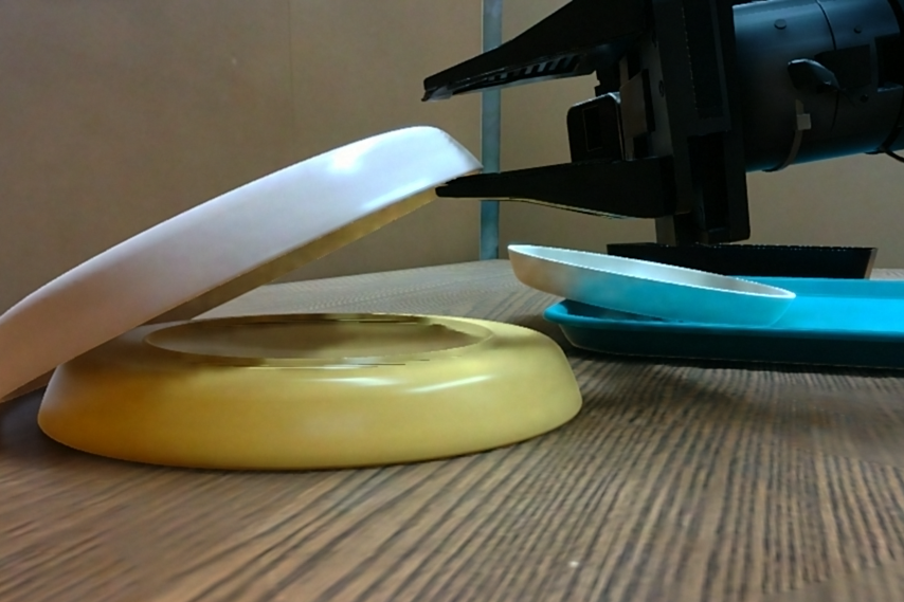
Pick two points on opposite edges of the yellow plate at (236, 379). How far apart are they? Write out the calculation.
Actual size ≈ 15.9 cm
Edge pixels: (45, 391), (580, 391)
Size in pixels = 580 - 45 = 535 px
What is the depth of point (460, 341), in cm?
27.8
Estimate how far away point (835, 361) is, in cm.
35.9
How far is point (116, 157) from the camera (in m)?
0.63
